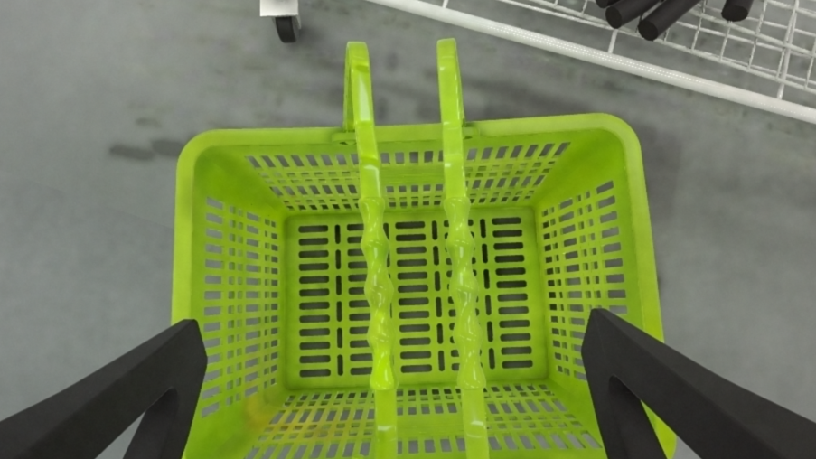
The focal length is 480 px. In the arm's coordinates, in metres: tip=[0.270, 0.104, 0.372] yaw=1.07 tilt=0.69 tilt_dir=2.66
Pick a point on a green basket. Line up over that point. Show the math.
Green basket: pixel (198, 180)
Going straight down, the gripper lands at: (406, 304)
Gap right in the image ≈ -0.157 m
Gap up in the image ≈ 0.094 m
Image right, in the arm's axes = (cos(yaw), sin(yaw)) = (cos(1.07), sin(1.07)) = (0.480, 0.877)
Image up, in the arm's axes = (-sin(yaw), cos(yaw)) = (-0.877, 0.480)
Move = gap right × image right + gap up × image up = -0.157 × (0.480, 0.877) + 0.094 × (-0.877, 0.480) = (-0.158, -0.093) m
New position = tip + move = (0.270, 0.104) + (-0.158, -0.093) = (0.112, 0.011) m
Distance to move = √((-0.158)² + (-0.093)²) = 0.183 m
Lined up before moving (within 0.02 m)? 0.183 ≥ 0.02, so no
